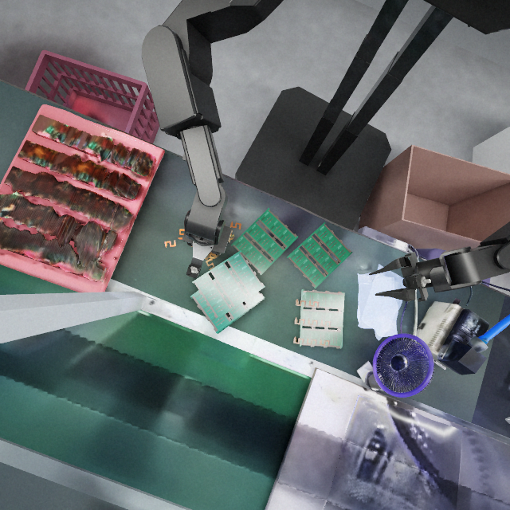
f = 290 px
Operator: farther from camera: the purple desk fan at [399, 370] or the white rail at [194, 323]? Reply in plain English.
Robot: It would be the white rail.
Operator: I'm wondering whether the purple desk fan at [399, 370] is less wide than 30 centimeters. True or false?
Robot: true
Operator: For the log: distance between the red tray at [74, 280] and the white rail at [194, 323], in centimetres? Reply in plain English.
Robot: 30.6 centimeters
